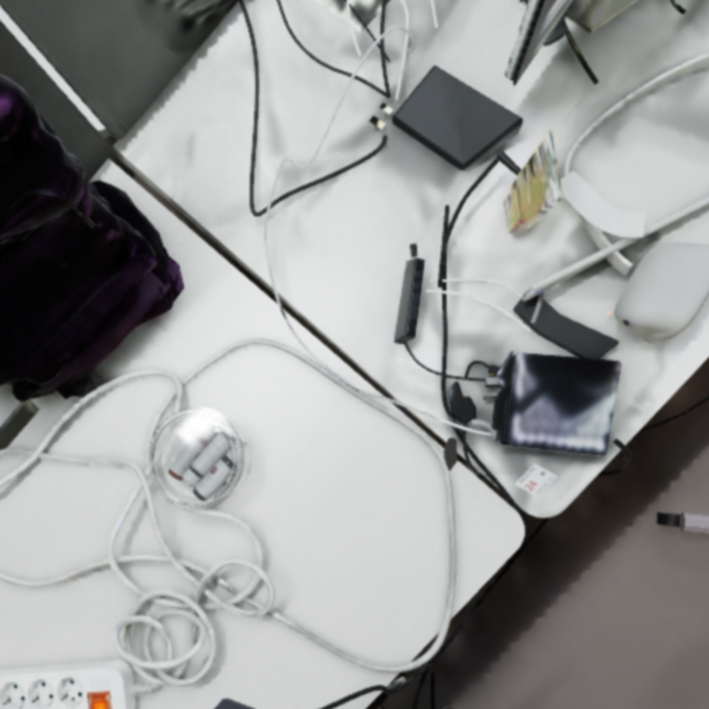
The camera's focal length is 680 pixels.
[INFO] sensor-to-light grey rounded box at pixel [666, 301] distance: 82 centimeters
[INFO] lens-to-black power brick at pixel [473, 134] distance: 91 centimeters
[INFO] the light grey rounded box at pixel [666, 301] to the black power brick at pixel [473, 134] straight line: 31 centimeters
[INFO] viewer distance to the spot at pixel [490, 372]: 88 centimeters
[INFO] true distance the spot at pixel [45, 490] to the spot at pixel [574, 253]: 77 centimeters
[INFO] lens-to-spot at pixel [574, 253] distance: 92 centimeters
